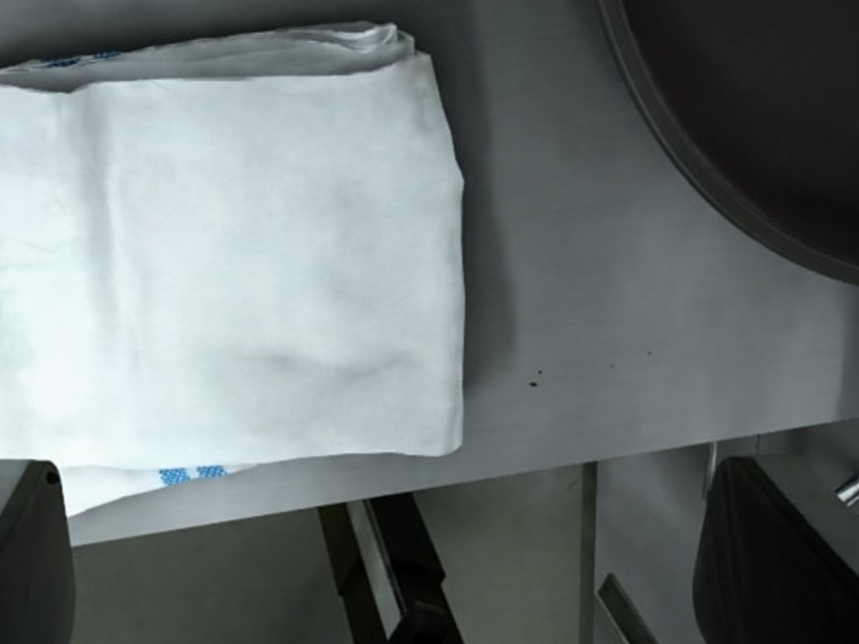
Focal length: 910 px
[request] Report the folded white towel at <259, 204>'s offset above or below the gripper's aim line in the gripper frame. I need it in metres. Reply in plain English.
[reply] The gripper's vertical error to the folded white towel at <259, 204>, expressed in its own frame, is 0.015 m down.
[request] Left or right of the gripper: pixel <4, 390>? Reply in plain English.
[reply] To grasp pixel <4, 390>, the jaws have to slide left.
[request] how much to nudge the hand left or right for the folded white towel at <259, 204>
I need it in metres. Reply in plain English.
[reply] The left-right offset of the folded white towel at <259, 204> with respect to the end effector is 0.026 m left.
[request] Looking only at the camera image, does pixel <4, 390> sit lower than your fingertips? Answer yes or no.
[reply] No.
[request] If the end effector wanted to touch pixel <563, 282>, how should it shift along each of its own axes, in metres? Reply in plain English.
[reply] Measured from the fingertips in the gripper's own frame, pixel <563, 282> lies 0.087 m right, 0.055 m down and 0.243 m forward.
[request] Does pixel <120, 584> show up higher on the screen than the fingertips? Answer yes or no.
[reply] No.
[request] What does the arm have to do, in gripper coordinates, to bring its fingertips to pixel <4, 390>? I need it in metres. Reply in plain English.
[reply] In the end effector's own frame, reaching pixel <4, 390> takes a move of 0.117 m left, 0.081 m down and 0.202 m forward.
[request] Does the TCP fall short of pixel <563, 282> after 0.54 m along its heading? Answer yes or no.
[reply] no
